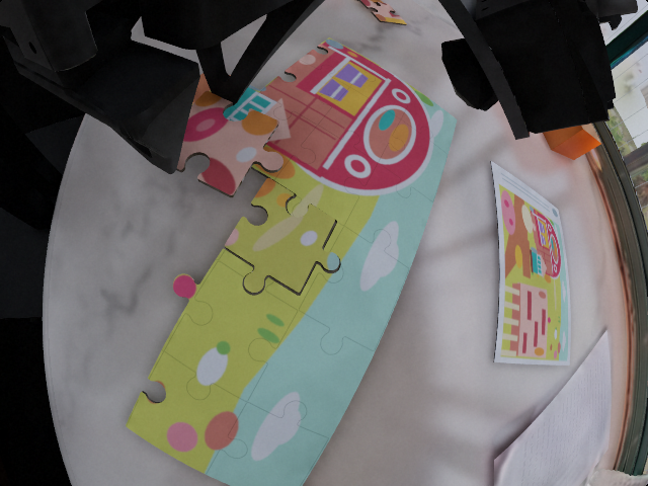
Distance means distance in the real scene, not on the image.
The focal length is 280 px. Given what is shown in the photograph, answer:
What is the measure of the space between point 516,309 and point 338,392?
157 millimetres

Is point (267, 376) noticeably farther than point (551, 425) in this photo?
No

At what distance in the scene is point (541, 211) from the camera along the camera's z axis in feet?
0.751

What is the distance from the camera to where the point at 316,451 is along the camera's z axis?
0.117 meters

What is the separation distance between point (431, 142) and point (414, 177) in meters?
0.045

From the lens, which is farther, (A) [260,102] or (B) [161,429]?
(A) [260,102]

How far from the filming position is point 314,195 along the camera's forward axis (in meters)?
0.157

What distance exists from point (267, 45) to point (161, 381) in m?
0.156

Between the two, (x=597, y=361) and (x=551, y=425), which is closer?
(x=551, y=425)

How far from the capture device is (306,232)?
14.9 centimetres

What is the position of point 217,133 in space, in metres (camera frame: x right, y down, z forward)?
(-0.050, -0.051, 0.117)

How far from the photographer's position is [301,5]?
69 mm

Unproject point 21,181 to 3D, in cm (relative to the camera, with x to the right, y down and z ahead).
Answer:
(-65.0, -13.2, 33.0)

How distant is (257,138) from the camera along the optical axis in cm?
12.2

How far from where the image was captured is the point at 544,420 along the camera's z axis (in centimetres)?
16.1

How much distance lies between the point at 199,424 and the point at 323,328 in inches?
3.21

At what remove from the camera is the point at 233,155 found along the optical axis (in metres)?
0.116

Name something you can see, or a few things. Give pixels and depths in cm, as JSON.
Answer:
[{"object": "partly assembled jigsaw puzzle", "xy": [247, 419], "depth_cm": 11.4}, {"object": "puzzle picture card", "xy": [534, 259], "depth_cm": 20.4}, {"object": "white paper sheet", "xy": [580, 417], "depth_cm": 18.0}]
